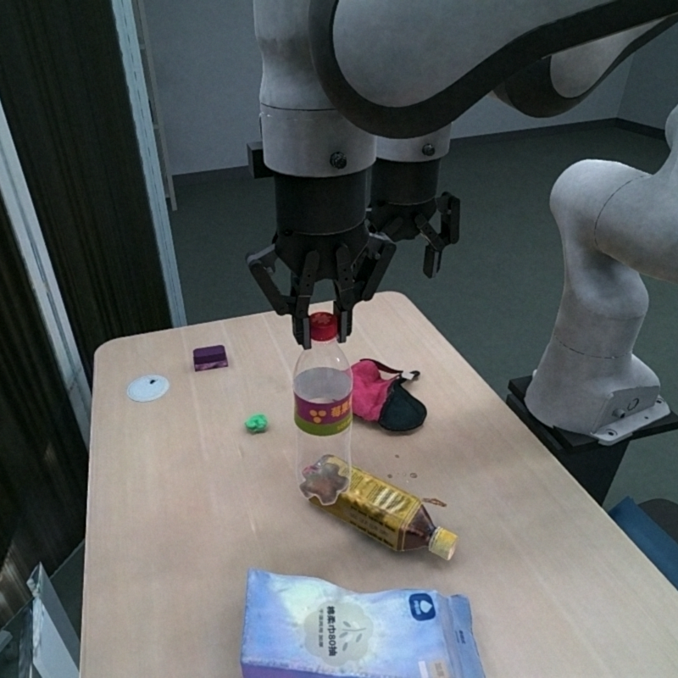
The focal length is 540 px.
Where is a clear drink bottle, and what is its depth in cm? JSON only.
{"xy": [329, 439], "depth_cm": 56.1}
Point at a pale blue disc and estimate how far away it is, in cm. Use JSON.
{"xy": [151, 384], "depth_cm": 101.4}
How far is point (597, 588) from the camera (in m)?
0.66
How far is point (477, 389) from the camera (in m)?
0.97
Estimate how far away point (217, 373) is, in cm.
103.9
